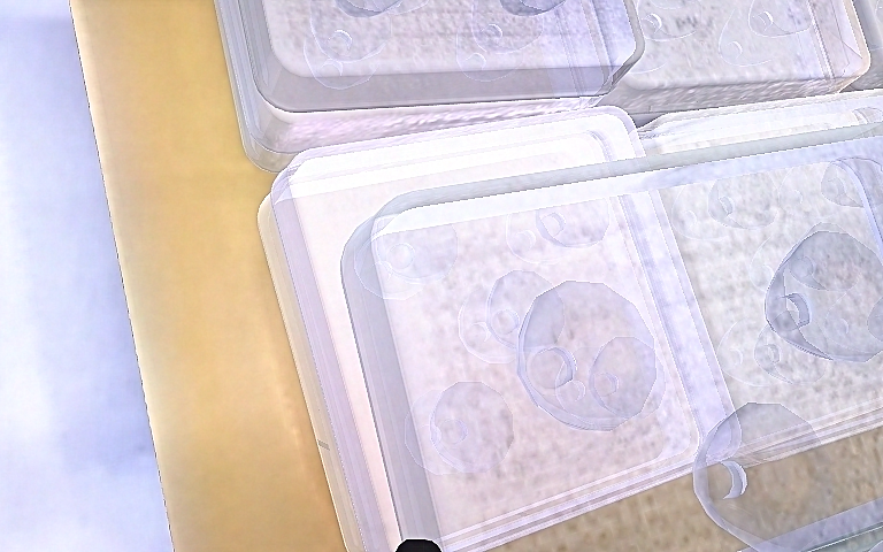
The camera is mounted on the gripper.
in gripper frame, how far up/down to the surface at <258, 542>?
Down: 5.9 cm

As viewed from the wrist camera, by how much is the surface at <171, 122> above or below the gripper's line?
Up: 3.1 cm

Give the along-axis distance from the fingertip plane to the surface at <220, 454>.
Approx. 9.0 cm

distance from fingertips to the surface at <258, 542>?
Approx. 10.7 cm

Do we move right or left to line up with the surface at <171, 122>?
Left

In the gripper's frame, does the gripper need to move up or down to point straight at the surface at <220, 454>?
Down

